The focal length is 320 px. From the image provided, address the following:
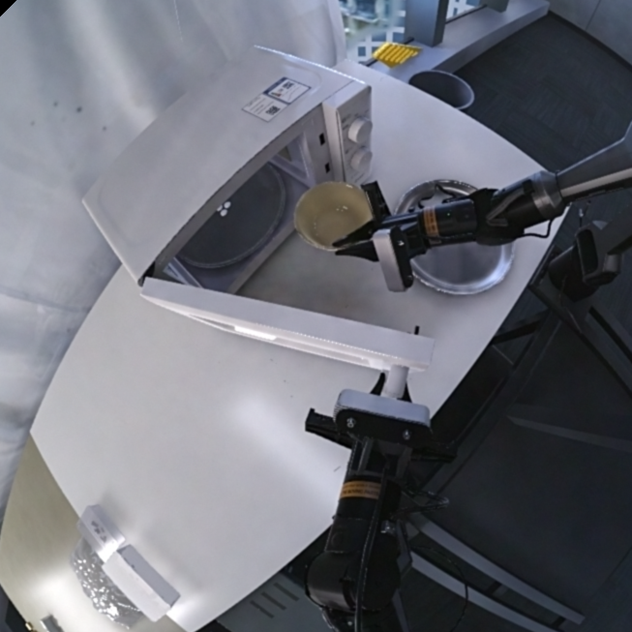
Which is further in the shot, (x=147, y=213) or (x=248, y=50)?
(x=248, y=50)

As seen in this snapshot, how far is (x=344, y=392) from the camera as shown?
0.251 m

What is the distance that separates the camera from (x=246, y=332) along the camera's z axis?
0.520 m

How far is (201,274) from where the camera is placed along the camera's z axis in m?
0.579

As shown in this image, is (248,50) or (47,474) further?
(47,474)

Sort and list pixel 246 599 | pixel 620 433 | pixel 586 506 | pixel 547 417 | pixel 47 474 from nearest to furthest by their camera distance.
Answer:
pixel 620 433 < pixel 547 417 < pixel 586 506 < pixel 246 599 < pixel 47 474

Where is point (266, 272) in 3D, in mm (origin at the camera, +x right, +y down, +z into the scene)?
(-97, -85, 610)

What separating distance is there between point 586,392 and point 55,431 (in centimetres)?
132.2

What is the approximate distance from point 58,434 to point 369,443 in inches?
34.53

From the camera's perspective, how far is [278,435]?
1.784ft

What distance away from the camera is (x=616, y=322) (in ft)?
1.555

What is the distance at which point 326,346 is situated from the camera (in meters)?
0.322

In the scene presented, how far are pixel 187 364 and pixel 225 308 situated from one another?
32.8cm

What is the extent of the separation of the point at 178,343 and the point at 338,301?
338 millimetres

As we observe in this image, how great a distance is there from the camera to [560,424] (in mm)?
325

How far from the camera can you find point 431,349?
292 mm

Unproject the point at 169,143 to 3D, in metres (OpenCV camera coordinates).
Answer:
(-0.231, -0.269, 0.407)
